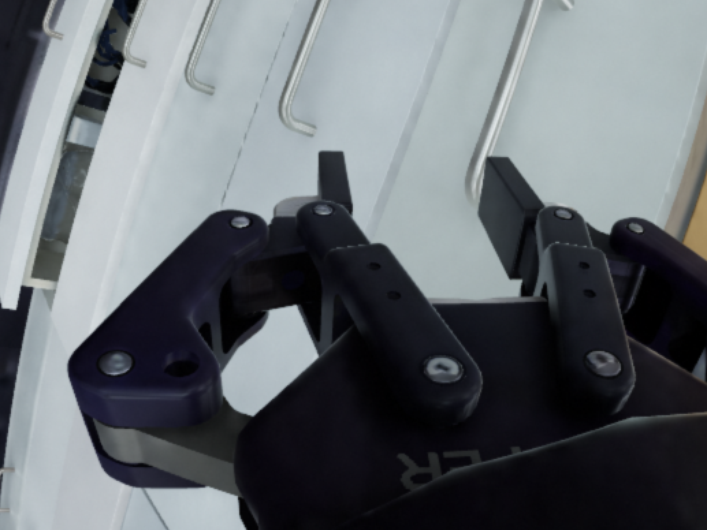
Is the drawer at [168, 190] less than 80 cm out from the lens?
Yep
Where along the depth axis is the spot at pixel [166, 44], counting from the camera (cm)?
49.0 cm
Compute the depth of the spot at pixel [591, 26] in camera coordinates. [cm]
21.9 cm
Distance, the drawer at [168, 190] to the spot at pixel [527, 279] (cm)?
38.8 cm
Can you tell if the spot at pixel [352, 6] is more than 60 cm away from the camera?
Nope
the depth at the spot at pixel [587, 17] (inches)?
8.7 in
